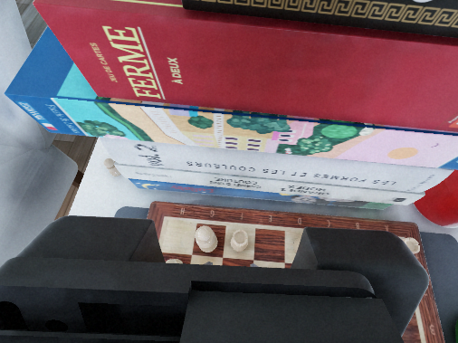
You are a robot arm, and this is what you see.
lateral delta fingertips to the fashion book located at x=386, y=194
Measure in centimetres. 14.9 cm to the right or so.
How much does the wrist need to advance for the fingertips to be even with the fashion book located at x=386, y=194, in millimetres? 106 mm.
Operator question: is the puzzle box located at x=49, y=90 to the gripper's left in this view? yes
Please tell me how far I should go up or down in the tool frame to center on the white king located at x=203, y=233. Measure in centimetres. It's 1.9 cm down in the gripper's frame.
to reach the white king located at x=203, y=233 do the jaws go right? no
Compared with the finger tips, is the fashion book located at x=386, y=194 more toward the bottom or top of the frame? The fashion book located at x=386, y=194 is closer to the top edge than the finger tips.
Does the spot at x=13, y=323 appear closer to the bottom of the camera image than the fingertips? Yes.
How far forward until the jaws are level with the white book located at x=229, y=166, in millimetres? About 96 mm along the axis.
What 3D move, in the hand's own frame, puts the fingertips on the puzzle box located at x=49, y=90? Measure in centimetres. You'd move 12.1 cm to the left, 9.2 cm up and 6.2 cm forward.
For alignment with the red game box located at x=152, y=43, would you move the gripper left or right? Left.
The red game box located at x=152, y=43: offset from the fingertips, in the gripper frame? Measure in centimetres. The fingertips will meet the red game box located at x=152, y=43 after a gripper-frame move of 3.7 cm to the left, 12.2 cm up and 2.8 cm forward.
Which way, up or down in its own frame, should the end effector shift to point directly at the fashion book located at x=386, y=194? To aim directly at the fashion book located at x=386, y=194, the end effector must shift, in its own frame, down.
